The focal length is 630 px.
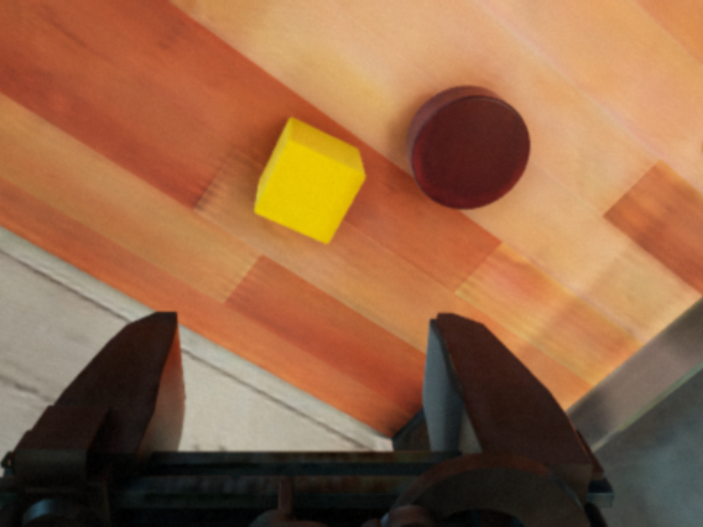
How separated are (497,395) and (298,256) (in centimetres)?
14.9

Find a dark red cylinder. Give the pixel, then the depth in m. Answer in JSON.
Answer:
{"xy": [482, 129], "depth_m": 0.212}

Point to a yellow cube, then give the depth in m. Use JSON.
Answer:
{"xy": [306, 164], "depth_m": 0.201}

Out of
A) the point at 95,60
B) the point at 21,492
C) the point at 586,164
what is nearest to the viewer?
the point at 21,492

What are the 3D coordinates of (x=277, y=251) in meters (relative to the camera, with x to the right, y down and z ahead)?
(-0.029, -0.005, 0.247)

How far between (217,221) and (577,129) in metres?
0.138

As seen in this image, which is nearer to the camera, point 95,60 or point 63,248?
point 95,60

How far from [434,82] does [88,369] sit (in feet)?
0.509

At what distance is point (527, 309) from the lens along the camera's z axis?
0.269 metres

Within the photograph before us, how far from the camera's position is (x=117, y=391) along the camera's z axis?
0.361 feet

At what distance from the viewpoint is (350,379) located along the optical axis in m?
0.281

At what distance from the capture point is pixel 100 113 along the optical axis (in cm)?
21.6

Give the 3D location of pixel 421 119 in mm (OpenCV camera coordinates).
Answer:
(24, -49, 215)

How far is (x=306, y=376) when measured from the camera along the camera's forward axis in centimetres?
27.9

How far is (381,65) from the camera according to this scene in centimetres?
21.6

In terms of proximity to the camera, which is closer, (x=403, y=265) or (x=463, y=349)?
(x=463, y=349)

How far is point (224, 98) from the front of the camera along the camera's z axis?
0.713 feet

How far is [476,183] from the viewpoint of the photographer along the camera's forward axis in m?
0.221

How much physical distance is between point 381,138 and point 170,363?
13.3 cm
